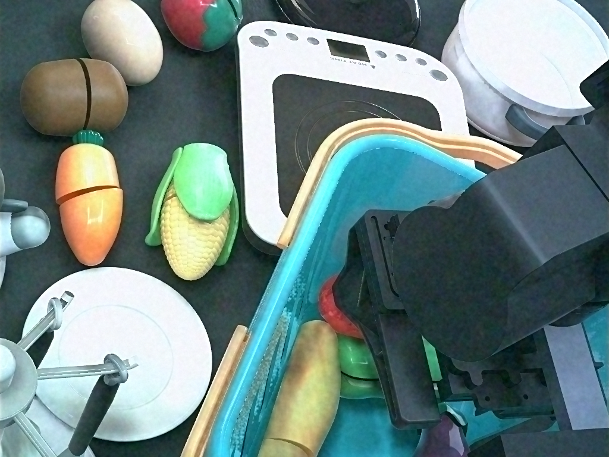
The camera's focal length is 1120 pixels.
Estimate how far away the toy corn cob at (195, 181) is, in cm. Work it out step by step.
Real span: about 3.4 cm
Edges: (173, 181), (232, 181)
Apparent span = 232 - 173 = 59 px
Depth = focal length * real span / apparent span = 1120 * 3.4 / 59 = 64.5 cm
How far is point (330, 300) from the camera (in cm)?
59.6
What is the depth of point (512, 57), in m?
0.82
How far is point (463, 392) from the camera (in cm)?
47.8
